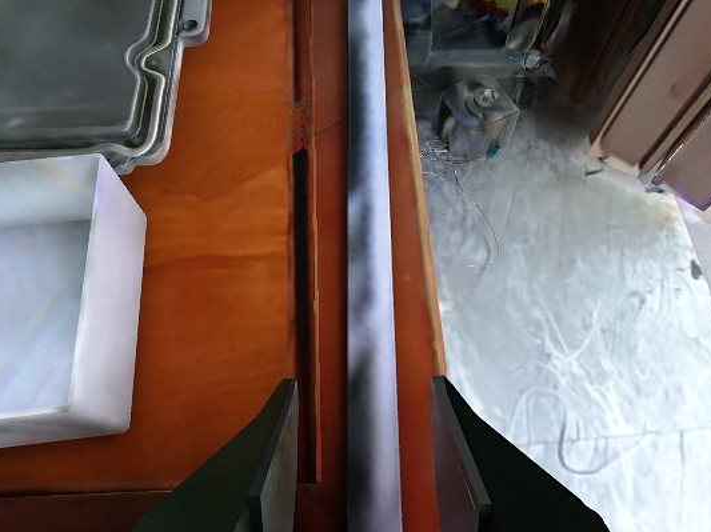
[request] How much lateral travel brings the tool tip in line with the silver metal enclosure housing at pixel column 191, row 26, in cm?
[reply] left: 9.0 cm
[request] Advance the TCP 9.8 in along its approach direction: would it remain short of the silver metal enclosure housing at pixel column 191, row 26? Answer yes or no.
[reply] no
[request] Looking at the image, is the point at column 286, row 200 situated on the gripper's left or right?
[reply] left
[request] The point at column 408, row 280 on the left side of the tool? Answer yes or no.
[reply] no
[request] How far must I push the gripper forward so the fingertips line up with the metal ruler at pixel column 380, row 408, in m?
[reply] 0.028 m
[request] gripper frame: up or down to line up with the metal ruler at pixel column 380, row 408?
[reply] down
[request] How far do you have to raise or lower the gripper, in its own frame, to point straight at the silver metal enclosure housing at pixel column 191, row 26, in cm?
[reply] up: 14.6 cm
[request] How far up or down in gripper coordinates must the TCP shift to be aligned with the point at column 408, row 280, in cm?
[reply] up: 2.7 cm
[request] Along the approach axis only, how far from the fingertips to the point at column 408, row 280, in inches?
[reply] 2.7 in
